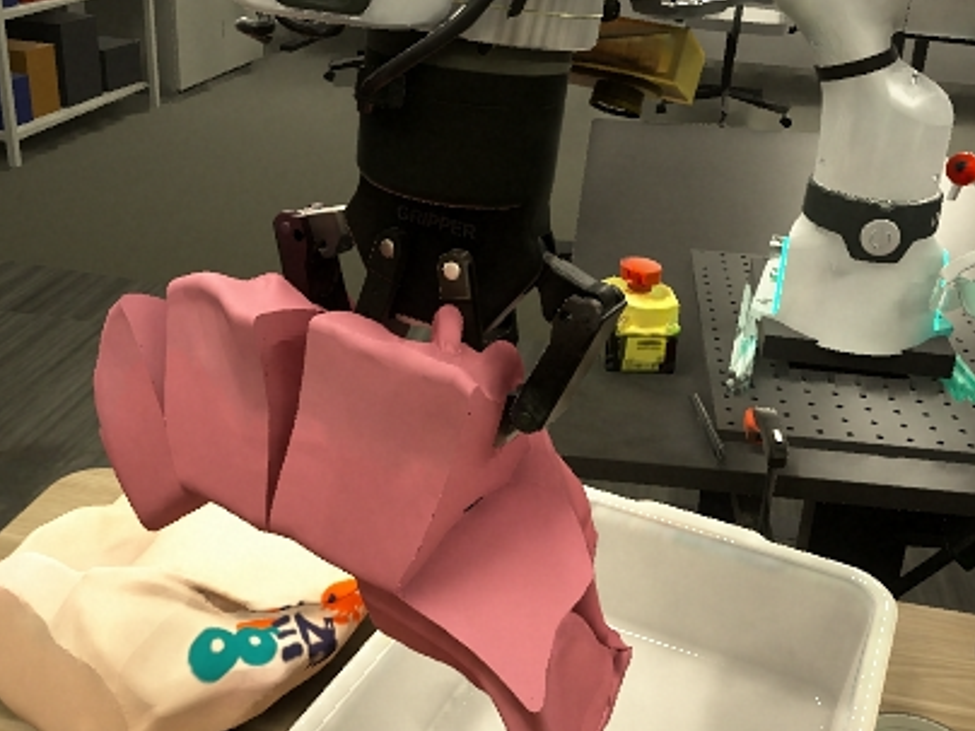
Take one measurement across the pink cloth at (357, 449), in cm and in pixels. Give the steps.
Actual size ≈ 22.5 cm
Endpoints: (109, 308), (595, 585)
Size in pixels = √((595 - 109)² + (585 - 308)²) = 559 px
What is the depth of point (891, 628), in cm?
65.4
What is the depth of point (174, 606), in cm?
66.2
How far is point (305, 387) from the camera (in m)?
0.390
